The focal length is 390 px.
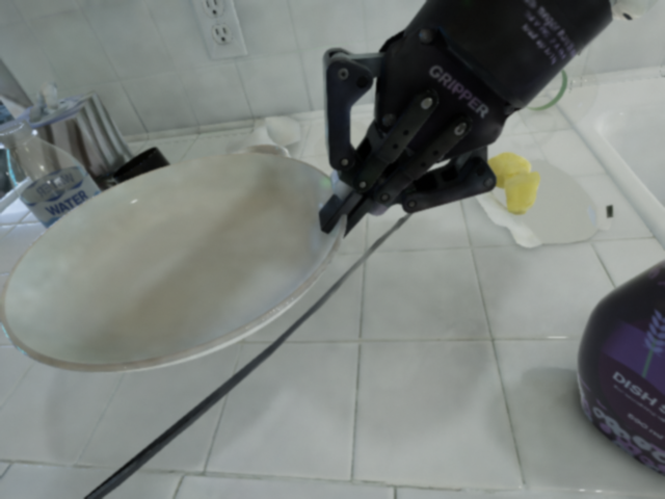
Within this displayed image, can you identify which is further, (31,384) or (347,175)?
(31,384)

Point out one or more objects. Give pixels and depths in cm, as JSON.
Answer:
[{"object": "cream plate", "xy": [182, 282], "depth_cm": 25.5}]

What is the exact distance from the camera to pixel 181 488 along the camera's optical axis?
280 millimetres

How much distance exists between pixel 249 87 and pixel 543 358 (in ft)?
2.017

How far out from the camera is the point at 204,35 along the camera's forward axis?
624 mm

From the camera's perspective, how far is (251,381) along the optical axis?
0.334 metres

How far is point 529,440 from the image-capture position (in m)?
0.263

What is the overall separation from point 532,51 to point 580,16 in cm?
2.0

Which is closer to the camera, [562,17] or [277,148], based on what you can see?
[562,17]

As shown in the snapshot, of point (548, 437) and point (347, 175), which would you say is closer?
point (347, 175)

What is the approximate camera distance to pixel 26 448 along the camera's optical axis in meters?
0.326

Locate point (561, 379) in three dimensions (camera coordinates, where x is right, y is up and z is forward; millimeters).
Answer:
(172, -98, 289)

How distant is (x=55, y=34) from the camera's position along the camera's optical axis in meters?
0.652

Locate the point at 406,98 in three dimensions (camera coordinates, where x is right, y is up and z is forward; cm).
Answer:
(3.9, 7.9, 20.1)

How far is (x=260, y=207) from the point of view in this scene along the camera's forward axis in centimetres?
31.4

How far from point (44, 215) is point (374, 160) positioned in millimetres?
334

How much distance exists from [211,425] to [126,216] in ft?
0.602

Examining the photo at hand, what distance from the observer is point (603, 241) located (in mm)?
377
